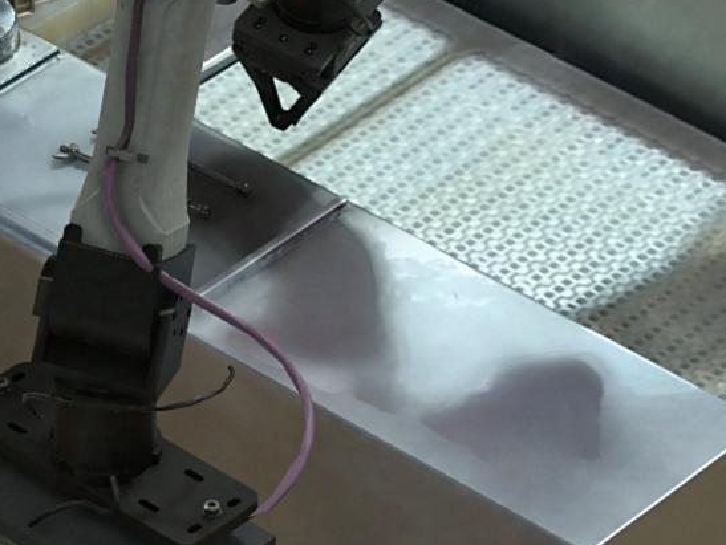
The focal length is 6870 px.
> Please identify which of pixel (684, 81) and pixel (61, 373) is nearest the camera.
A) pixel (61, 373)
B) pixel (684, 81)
A)
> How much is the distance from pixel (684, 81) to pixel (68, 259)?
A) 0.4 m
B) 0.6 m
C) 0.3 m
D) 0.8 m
D)
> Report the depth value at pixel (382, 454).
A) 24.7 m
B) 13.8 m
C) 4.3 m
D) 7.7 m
C)
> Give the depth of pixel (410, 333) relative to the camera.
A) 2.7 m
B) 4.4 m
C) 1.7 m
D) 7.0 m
B)
